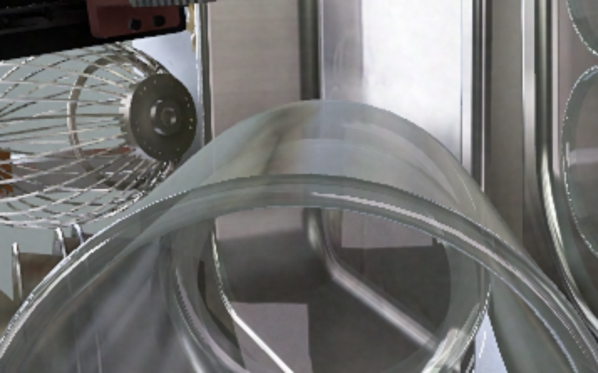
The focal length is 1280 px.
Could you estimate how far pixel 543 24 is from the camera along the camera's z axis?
345 mm

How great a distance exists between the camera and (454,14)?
1.782 ft

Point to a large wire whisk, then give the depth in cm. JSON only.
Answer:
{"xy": [158, 106], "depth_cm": 114.9}

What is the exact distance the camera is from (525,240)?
36.7 centimetres

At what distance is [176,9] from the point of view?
389 mm

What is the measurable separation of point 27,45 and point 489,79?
5.62 inches

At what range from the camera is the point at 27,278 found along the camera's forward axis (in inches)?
42.96

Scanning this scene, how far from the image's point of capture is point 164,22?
1.263 feet

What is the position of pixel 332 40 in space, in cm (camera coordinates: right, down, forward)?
(1.8, -7.8, 68.0)

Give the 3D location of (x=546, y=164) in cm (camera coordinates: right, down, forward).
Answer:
(6.9, -0.6, 35.2)

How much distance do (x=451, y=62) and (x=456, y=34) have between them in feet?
0.046

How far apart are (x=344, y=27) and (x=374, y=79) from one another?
44 millimetres

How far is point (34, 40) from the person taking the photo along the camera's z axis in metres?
0.380

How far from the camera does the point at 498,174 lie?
1.412 ft
